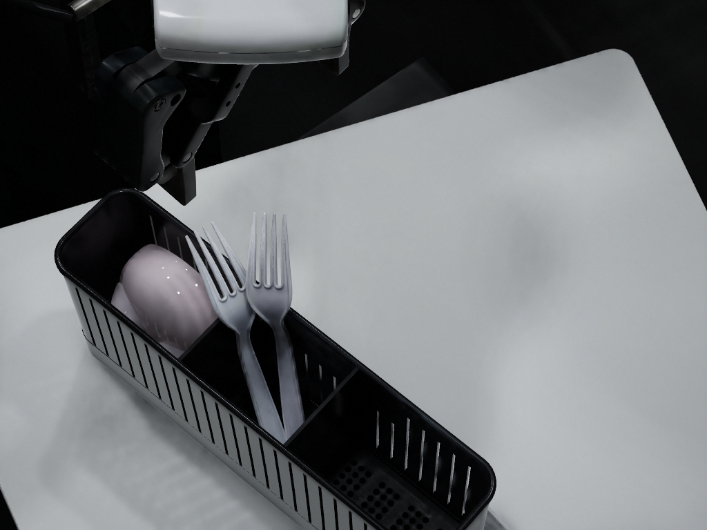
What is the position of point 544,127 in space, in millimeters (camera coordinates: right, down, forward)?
(116, -84, 1181)

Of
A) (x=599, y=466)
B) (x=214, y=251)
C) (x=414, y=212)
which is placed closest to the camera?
(x=214, y=251)

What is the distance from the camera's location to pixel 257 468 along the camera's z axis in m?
1.026

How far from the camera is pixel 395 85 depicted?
188.9 centimetres

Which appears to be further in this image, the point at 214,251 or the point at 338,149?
the point at 338,149

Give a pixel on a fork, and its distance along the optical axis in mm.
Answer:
(271, 300), 990 mm

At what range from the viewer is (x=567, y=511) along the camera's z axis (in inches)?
41.89

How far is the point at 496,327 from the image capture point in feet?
3.662

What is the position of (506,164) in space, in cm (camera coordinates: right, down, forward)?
(9.2, -6.1, 116.8)

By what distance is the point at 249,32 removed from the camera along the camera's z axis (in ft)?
2.062

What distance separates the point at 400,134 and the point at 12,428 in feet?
0.963

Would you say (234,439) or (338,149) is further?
(338,149)

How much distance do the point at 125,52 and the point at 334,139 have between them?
1.479 ft

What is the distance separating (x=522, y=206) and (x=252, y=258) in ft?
0.744

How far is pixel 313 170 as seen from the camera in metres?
1.164

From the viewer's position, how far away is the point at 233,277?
992 mm

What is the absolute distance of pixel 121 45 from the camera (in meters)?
1.471

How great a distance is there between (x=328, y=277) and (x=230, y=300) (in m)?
0.147
